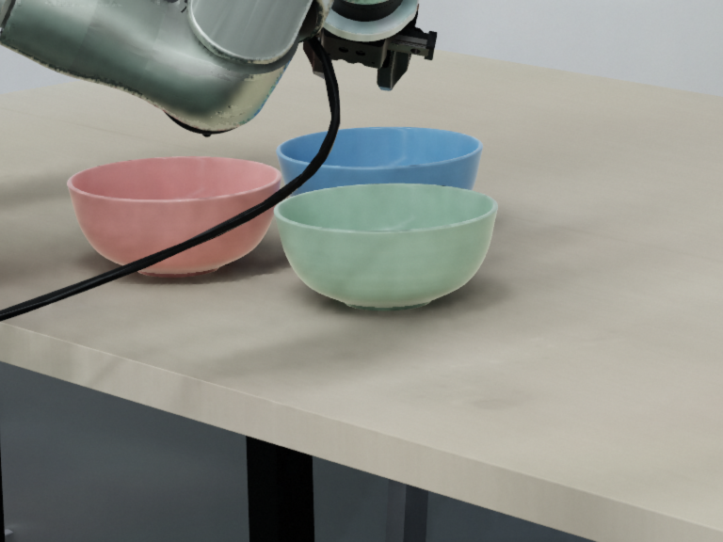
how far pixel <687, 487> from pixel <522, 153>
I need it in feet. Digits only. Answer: 2.7
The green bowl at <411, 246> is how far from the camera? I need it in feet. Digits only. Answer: 6.7
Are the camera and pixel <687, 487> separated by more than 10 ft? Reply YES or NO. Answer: NO
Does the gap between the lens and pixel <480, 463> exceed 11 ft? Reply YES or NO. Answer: NO
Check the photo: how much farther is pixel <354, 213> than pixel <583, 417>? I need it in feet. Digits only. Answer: 1.0
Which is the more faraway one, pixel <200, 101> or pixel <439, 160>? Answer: pixel <439, 160>
